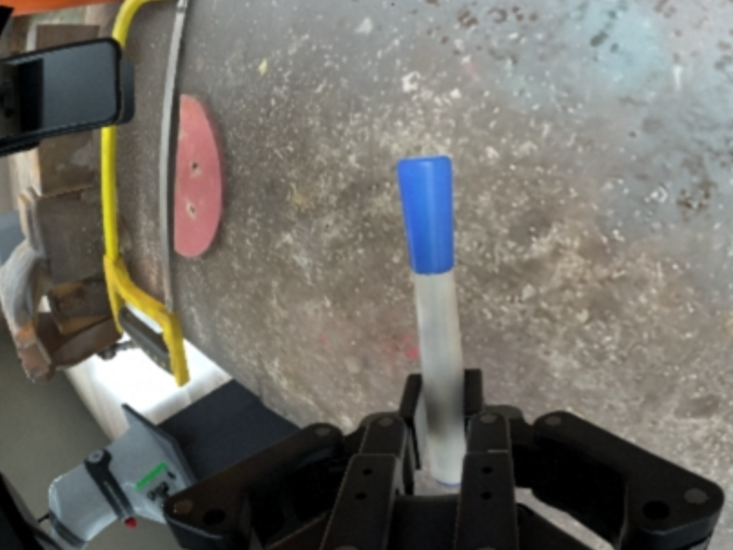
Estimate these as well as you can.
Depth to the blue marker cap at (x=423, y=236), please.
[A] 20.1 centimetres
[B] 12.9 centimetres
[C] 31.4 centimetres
[B] 12.9 centimetres
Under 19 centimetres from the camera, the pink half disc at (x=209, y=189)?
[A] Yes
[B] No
[B] No
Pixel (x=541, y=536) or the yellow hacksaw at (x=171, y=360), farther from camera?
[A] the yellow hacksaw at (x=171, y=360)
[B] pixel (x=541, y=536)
[A] the yellow hacksaw at (x=171, y=360)
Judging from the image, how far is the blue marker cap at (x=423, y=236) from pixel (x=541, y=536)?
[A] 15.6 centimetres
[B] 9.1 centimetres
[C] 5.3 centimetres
[B] 9.1 centimetres
